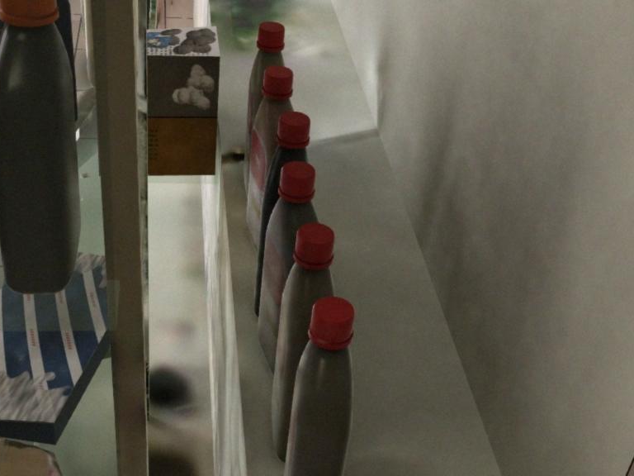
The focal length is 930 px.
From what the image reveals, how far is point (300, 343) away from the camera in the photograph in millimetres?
940

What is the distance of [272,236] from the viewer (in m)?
1.08

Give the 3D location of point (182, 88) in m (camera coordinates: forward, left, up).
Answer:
(1.536, 0.222, 0.248)

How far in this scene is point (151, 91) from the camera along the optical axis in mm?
1529

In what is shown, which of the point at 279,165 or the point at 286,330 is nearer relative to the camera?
the point at 286,330

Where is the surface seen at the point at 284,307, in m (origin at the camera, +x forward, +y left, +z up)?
(0.977, 0.034, -0.073)

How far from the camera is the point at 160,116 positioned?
1560 millimetres

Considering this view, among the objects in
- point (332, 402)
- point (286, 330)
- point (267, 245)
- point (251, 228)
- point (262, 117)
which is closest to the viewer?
point (332, 402)

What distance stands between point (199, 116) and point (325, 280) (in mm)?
697

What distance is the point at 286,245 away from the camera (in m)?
1.04

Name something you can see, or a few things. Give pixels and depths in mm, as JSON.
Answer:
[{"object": "bottle", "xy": [329, 371], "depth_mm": 851}]

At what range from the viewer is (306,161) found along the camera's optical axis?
1.16 meters

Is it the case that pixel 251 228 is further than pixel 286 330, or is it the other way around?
pixel 251 228

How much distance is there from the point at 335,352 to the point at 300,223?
225mm

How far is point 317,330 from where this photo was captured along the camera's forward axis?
0.85 metres

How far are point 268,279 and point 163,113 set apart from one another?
21.76 inches

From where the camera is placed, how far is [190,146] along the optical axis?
1603 mm

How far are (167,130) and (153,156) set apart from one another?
5.7 centimetres
